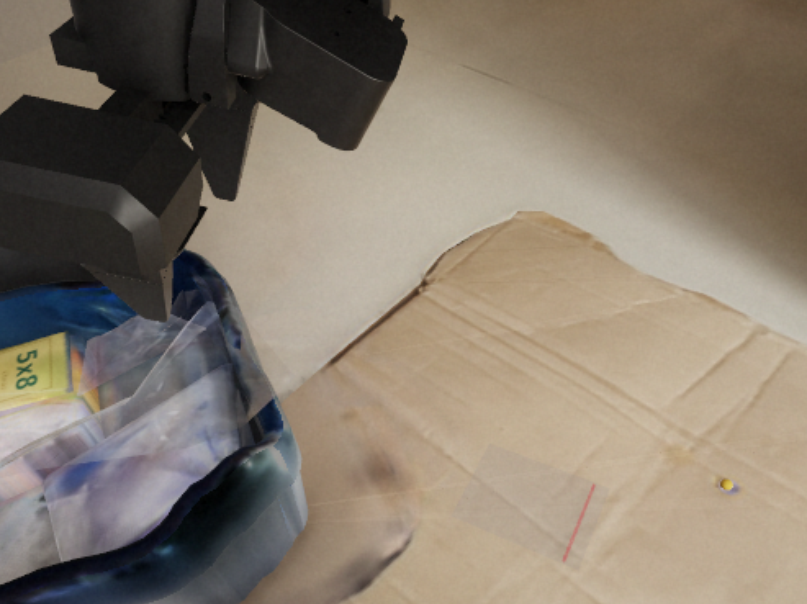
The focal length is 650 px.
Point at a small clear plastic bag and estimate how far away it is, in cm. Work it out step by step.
Position in the image: (500, 500)
Edge pixels: (468, 481), (594, 529)
Span in pixels = sqrt((594 - 468)**2 + (529 - 481)**2) = 135 px
Physical span ~ 7.8 cm
Distance = focal length * physical span / span in pixels = 650 * 7.8 / 135 = 37.6 cm
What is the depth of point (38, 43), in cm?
92.8
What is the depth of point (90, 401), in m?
0.412
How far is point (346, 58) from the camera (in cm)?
21.2
